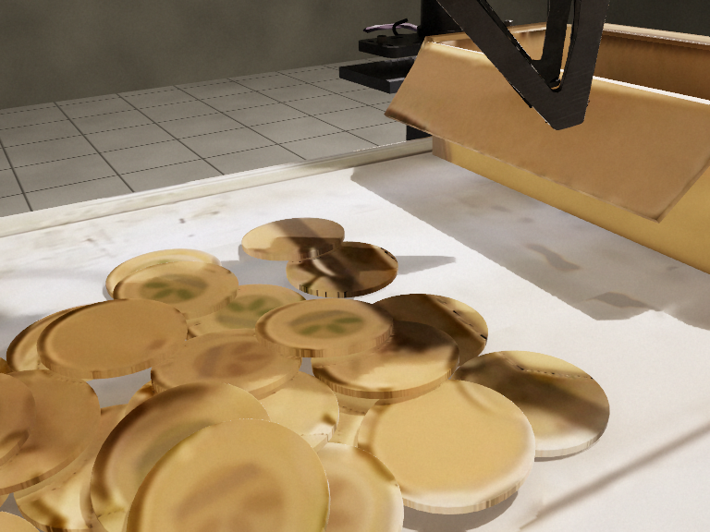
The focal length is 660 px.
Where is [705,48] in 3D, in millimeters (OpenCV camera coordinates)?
(222, -137, 418)

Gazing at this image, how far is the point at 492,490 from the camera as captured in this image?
0.188 metres

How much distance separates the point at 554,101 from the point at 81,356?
198 mm

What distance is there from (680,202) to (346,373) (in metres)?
0.190

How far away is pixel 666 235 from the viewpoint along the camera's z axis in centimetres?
32.7

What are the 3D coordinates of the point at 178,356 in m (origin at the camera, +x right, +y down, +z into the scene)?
(-0.066, 0.034, 0.248)

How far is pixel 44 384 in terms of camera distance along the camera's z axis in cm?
23.1

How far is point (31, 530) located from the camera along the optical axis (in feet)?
0.577

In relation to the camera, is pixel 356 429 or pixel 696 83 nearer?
pixel 356 429

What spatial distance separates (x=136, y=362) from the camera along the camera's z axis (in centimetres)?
23.8

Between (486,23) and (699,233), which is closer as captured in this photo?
(486,23)

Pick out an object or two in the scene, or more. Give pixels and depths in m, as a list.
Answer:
- shiny golden-brown disk (314, 242): 0.341 m

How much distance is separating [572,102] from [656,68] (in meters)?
0.253

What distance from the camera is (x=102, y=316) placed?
10.51 inches

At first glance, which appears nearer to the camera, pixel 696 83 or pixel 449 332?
pixel 449 332

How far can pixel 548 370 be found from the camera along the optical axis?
0.244 metres

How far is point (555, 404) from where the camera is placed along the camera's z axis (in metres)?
0.227

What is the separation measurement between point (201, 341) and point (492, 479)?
0.126m
